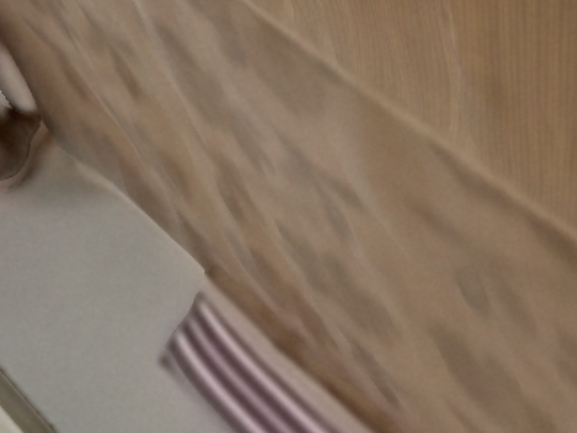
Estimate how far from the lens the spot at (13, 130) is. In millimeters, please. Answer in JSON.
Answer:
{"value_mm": 1799}
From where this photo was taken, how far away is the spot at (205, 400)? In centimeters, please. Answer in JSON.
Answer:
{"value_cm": 164.0}
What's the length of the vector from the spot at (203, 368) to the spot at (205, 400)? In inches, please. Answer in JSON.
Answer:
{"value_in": 1.7}
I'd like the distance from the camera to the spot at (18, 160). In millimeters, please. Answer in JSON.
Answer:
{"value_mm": 1815}
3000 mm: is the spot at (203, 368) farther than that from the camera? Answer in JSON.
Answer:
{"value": false}
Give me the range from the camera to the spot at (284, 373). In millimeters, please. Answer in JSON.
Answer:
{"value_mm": 1588}
